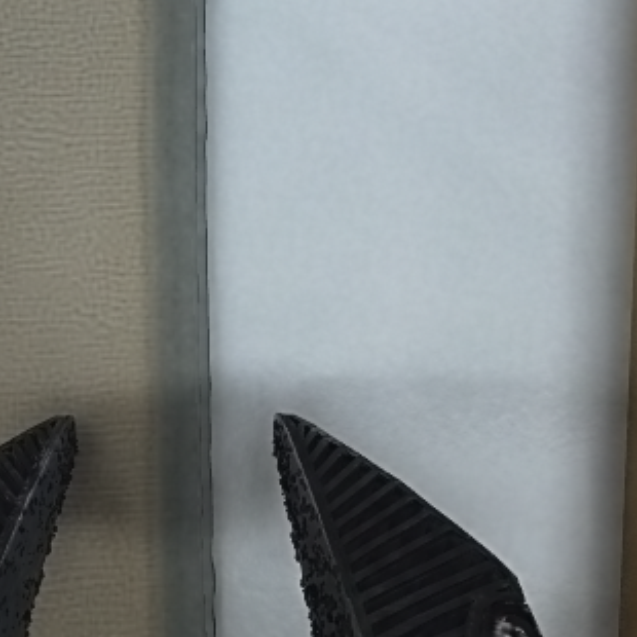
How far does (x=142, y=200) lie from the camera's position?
0.128m

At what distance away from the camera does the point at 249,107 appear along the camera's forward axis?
135 millimetres

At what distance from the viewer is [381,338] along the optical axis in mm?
148

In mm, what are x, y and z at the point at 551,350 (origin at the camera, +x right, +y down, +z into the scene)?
(53, 6, 157)

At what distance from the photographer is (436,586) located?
102 mm

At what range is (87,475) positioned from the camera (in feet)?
0.436

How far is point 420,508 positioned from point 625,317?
0.258ft

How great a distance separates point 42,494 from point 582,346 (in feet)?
0.417

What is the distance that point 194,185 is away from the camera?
5.14 inches

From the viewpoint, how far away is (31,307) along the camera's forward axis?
12.6 cm

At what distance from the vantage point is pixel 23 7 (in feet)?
0.382

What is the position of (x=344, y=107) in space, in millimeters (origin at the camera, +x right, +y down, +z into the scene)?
(5, -52, 140)

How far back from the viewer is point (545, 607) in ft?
0.537

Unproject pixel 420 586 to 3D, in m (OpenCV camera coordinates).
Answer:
(0.014, 0.041, 0.105)

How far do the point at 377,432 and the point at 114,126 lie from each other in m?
0.096

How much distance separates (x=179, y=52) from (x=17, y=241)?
5.8cm

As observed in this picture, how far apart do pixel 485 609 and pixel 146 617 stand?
0.078 m
